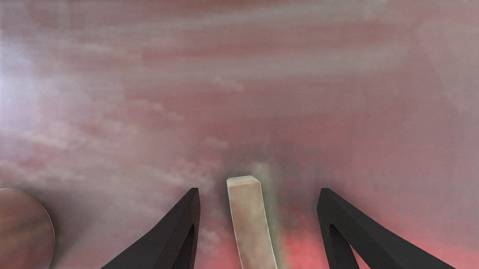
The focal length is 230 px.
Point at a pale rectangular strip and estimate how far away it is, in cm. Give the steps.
Location: (251, 256)
Endpoints: (233, 227), (266, 220)
Span in the image = √((266 - 233)² + (227 - 220)²) = 34 px
Actual span ≈ 1.5 cm
Distance = focal length × actual span / span in the image = 230 × 1.5 / 34 = 10.1 cm
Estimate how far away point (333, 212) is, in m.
0.088
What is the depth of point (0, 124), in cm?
13.7
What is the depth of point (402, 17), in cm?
10.6
